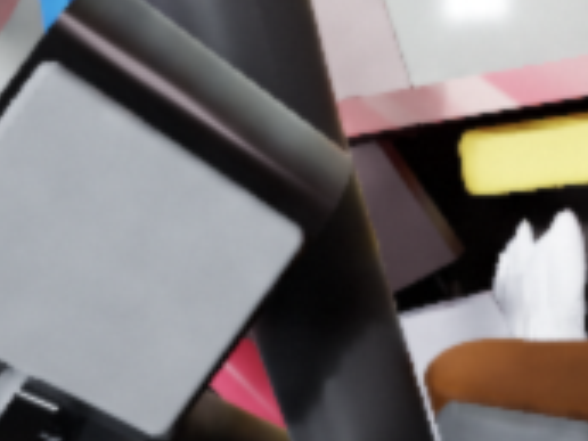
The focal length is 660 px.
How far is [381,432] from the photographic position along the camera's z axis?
0.084m

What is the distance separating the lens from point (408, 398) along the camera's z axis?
0.286 ft

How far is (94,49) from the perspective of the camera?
56 mm

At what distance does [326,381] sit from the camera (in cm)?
8.3

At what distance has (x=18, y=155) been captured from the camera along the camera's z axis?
0.178 ft

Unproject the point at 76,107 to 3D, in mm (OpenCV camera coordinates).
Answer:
(-17, -9, 54)

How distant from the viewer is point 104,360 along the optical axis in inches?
2.33

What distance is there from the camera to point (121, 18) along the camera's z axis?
0.057 meters

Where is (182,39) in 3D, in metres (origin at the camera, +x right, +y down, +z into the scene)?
(-0.010, -0.017, 0.061)

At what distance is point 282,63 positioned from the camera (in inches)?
3.11

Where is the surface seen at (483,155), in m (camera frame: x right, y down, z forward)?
(0.048, -0.016, 0.160)

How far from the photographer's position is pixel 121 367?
2.35 inches
